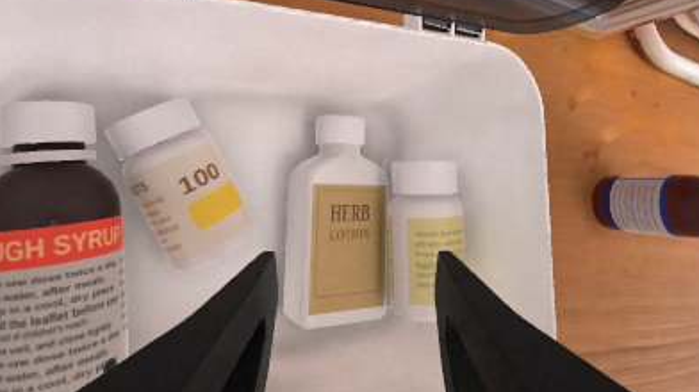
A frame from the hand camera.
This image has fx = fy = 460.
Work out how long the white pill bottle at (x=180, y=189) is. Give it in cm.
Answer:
6.8 cm
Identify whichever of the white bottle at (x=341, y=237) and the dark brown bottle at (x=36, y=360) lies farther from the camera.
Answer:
The white bottle
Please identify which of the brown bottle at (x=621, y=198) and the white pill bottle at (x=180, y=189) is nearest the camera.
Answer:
The white pill bottle
